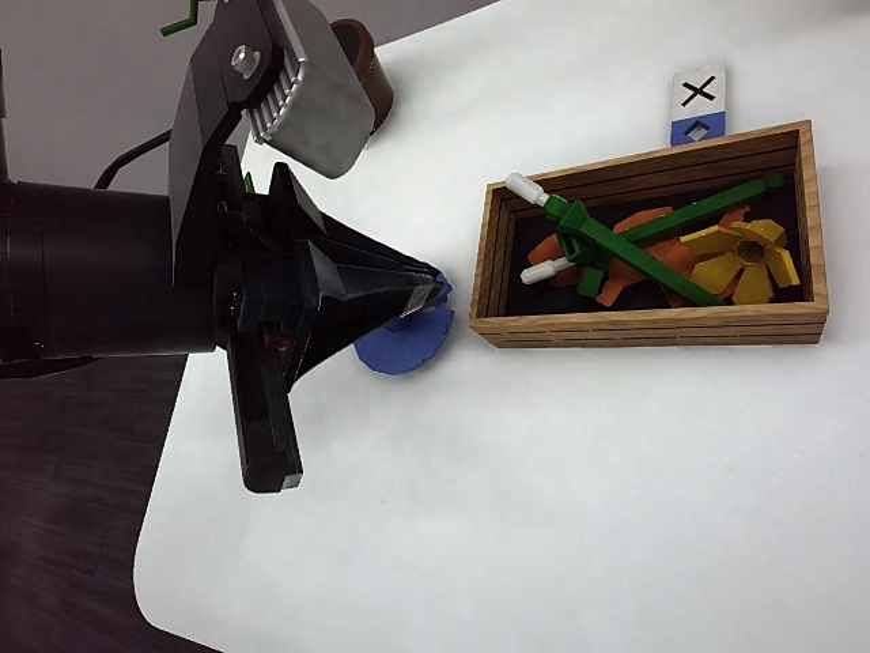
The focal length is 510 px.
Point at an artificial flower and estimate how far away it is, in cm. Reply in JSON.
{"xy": [658, 272], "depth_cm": 21.1}
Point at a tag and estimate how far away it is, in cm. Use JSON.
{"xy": [688, 110], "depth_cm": 25.7}
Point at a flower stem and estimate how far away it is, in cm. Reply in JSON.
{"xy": [740, 195], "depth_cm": 22.0}
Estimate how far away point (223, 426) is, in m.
0.36
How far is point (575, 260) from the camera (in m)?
0.23
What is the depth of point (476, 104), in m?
0.34
